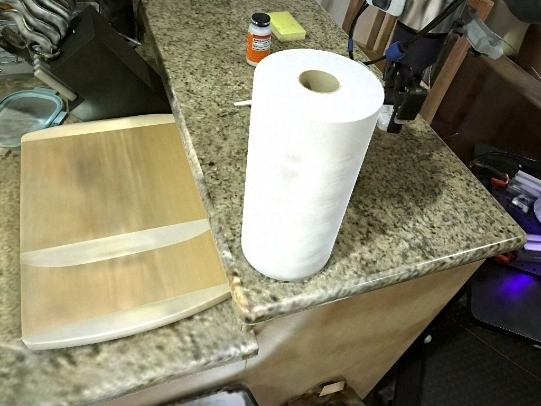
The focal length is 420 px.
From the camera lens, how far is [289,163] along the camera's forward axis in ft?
1.419

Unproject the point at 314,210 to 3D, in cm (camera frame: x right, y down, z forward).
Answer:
(5.0, 0.9, 48.1)

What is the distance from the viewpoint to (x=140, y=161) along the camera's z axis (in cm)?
84.2

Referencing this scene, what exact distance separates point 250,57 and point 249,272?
54.9 cm

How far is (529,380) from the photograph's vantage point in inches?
61.02

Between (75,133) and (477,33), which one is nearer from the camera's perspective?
(477,33)

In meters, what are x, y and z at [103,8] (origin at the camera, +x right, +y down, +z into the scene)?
(-0.439, -0.511, 1.109)

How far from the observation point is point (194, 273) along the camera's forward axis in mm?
686

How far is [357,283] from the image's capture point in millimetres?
606

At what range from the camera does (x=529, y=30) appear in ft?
5.468

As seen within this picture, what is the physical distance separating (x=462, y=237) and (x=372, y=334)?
1.055 ft

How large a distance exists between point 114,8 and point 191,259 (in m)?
0.771

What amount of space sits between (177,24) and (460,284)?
0.887 metres

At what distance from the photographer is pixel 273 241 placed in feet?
1.750

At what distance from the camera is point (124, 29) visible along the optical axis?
3.771 feet

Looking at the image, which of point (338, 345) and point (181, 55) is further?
point (181, 55)

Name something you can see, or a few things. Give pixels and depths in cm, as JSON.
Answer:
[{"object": "yellow block", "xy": [285, 26], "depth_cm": 105.8}, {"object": "knife block", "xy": [122, 91], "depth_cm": 88.2}, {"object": "white paper towel roll", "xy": [304, 138], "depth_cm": 40.4}]

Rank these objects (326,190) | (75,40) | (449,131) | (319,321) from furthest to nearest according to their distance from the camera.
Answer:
(449,131)
(75,40)
(319,321)
(326,190)
